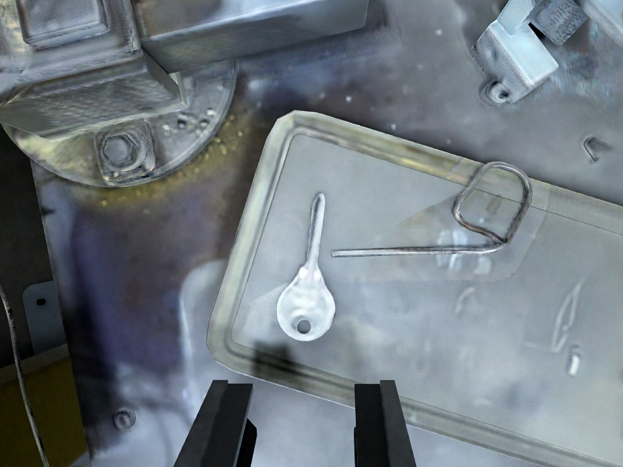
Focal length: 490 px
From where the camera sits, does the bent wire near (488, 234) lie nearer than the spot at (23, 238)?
Yes.
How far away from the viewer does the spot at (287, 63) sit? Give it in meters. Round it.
~0.22 meters.
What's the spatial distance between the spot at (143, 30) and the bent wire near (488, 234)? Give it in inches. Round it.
~6 inches.
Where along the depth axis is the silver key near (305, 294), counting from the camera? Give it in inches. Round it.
~7 inches.
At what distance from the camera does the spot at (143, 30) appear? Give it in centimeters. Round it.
~17 centimeters.
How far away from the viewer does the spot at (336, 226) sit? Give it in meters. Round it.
~0.18 meters.
